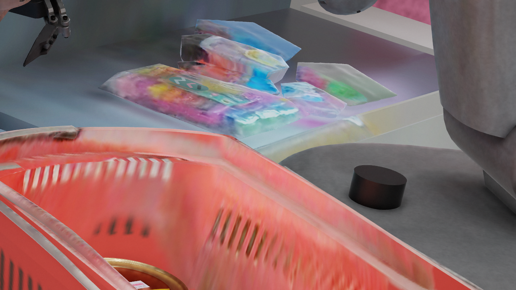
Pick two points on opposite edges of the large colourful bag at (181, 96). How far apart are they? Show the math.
Actual size ≈ 24.7 cm
Edges: (110, 77), (286, 124)
Apparent size = √((286 - 110)² + (124 - 77)²) = 182 px
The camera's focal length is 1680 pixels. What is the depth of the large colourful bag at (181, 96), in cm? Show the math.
Depth = focal length × actual size / apparent size = 1680 × 24.7 / 182 = 228.0 cm
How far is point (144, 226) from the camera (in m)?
1.790
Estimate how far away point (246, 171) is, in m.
1.779
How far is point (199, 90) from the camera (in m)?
2.262
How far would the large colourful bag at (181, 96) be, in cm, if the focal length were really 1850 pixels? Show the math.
Depth = focal length × actual size / apparent size = 1850 × 24.7 / 182 = 251.1 cm
